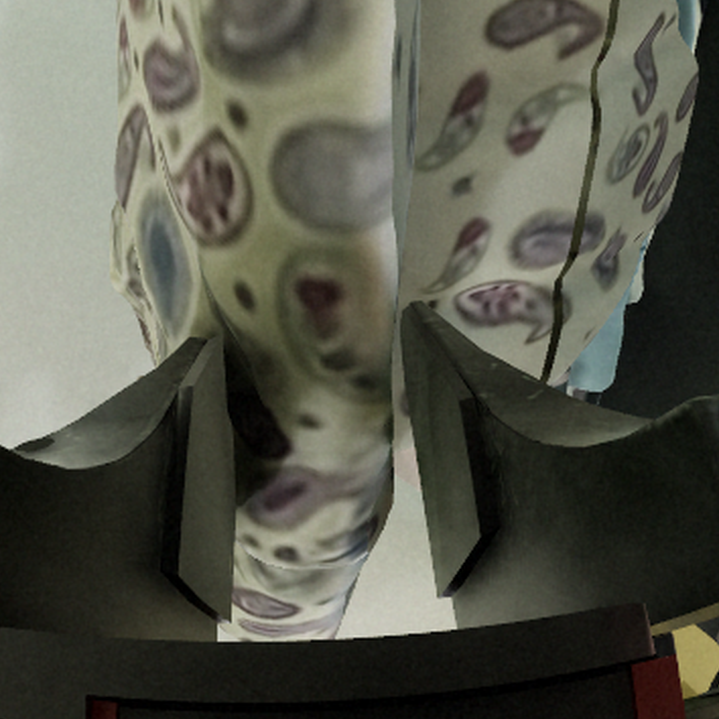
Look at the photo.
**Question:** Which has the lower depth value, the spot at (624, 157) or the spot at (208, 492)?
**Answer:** Of the spot at (208, 492) and the spot at (624, 157), the one nearer the lens is the spot at (208, 492).

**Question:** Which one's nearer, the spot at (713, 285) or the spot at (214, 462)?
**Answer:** Out of the spot at (713, 285) and the spot at (214, 462), closest to the camera is the spot at (214, 462).

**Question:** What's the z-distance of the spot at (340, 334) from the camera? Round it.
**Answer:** The picture puts the spot at (340, 334) at a depth of 10 centimeters.

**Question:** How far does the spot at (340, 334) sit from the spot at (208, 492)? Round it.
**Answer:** The vector from the spot at (208, 492) to the spot at (340, 334) has a length of 3 centimeters.

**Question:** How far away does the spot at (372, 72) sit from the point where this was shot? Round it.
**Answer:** The spot at (372, 72) lies at roughly 7 centimeters from the camera.

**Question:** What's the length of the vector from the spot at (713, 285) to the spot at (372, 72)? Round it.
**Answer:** The direct distance between the spot at (713, 285) and the spot at (372, 72) works out to 30 centimeters.

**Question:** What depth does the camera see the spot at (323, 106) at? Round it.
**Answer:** The camera is separated from the spot at (323, 106) by 8 centimeters.

